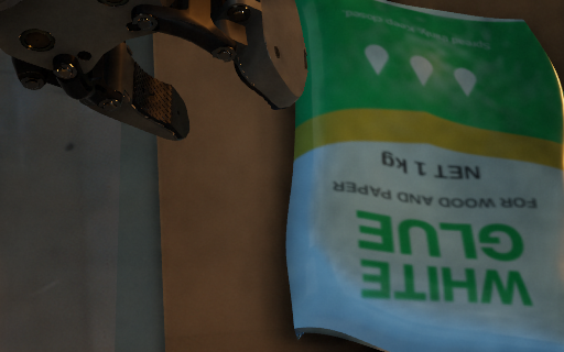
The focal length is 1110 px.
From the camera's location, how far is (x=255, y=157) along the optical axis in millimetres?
567

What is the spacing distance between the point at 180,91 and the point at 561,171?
200mm

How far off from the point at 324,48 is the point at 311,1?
0.115ft

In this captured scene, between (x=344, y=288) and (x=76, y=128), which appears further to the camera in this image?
(x=76, y=128)

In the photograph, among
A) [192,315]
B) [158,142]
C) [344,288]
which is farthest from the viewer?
[158,142]

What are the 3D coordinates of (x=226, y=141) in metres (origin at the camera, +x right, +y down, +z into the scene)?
(-0.029, -0.018, 0.572)

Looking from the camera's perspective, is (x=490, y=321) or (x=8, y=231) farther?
(x=8, y=231)

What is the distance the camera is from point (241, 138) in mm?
573

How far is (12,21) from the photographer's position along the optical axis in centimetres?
40.1

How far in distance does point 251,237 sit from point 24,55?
0.166 m

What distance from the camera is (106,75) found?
0.451 metres

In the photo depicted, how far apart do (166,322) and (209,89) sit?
0.452ft

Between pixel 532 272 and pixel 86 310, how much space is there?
20.6 centimetres

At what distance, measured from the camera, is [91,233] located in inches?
21.40

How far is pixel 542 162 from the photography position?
1.793 ft

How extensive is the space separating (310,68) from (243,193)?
7.1 cm

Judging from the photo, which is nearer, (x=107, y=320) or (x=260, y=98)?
(x=107, y=320)

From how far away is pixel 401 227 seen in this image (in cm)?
51.0

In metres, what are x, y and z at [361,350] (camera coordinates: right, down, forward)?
(0.036, 0.080, 0.509)

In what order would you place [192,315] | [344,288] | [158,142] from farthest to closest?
1. [158,142]
2. [192,315]
3. [344,288]

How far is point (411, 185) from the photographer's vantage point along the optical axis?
0.531 m

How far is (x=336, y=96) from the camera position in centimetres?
54.8

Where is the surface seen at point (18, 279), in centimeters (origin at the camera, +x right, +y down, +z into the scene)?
(-12.5, 4.9, 52.8)
